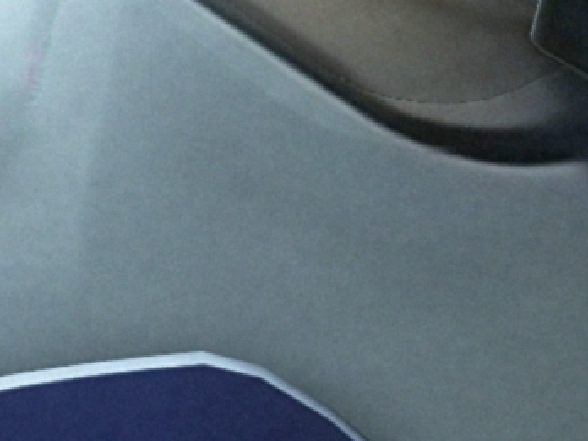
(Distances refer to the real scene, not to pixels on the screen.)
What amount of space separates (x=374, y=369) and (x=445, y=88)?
5.3cm

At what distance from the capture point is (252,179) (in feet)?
0.41

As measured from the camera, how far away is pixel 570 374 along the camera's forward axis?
104 mm

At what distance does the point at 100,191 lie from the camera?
0.12 m

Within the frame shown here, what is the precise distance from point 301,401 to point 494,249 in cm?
3.6

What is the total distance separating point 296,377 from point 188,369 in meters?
0.01

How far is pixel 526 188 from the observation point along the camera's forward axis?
127mm

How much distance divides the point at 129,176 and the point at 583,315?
0.06m

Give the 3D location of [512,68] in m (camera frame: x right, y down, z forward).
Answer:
(0.031, -0.022, 0.146)

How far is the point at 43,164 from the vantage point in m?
0.13

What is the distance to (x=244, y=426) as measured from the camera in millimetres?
84

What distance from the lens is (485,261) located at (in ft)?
0.38

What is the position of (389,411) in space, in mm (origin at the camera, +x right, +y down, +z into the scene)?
(9, 19, 99)

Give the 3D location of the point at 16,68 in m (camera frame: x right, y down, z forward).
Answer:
(-0.040, -0.022, 0.144)

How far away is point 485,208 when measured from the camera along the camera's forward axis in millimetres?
123

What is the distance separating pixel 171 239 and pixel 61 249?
0.01 m

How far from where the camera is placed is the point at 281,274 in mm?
113

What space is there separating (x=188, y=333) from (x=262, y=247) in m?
0.02
